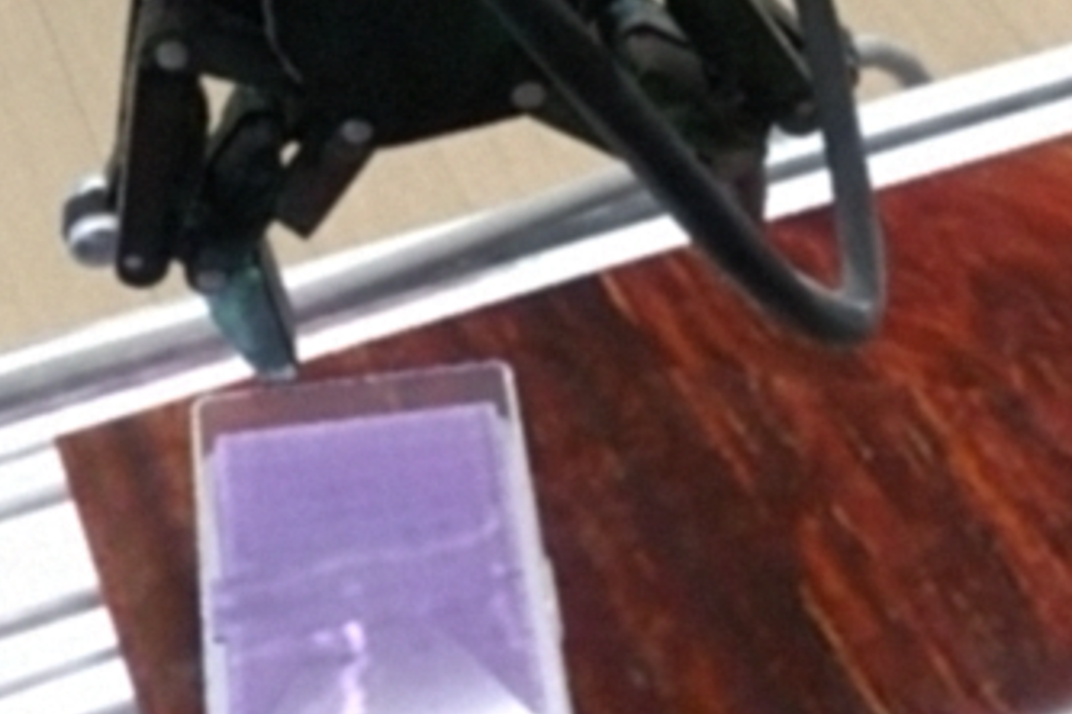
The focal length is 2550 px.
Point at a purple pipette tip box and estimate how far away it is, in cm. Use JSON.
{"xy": [436, 680], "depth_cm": 60.2}
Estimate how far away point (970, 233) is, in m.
0.807
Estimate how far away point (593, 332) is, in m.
0.772
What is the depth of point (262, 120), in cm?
51.4
